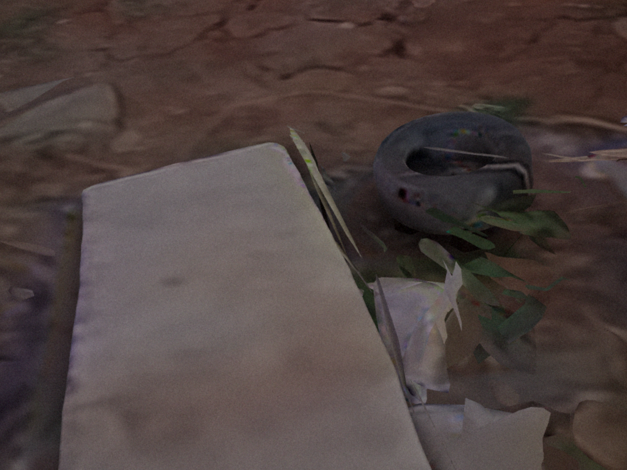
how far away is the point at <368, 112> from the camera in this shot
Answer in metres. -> 0.473 meters
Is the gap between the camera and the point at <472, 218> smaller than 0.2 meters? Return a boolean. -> false
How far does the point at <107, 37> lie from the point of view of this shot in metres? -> 0.601 meters
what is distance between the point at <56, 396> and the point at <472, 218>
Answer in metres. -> 0.197 meters
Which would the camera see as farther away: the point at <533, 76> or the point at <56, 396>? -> the point at <533, 76>
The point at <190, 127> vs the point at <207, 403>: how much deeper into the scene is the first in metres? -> 0.222 meters
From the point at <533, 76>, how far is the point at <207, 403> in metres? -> 0.329 meters
